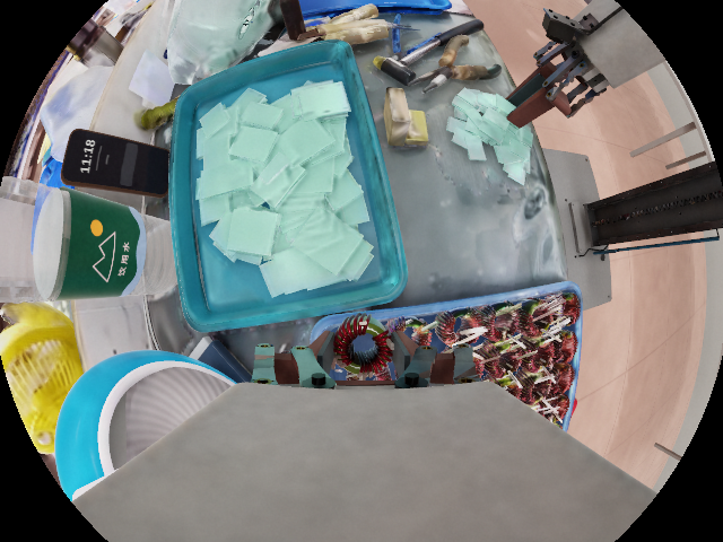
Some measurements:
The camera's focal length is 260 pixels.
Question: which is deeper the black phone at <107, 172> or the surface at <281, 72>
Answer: The surface at <281, 72>

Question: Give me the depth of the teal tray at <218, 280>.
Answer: 10.5 inches

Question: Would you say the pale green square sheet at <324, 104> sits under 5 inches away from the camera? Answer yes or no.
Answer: No

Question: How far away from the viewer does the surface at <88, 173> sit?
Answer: 6.3 inches

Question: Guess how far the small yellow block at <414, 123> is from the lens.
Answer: 10.4 inches

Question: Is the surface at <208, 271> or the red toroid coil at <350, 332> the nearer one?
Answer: The red toroid coil at <350, 332>

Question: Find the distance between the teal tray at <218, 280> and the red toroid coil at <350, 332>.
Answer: 7.5 inches

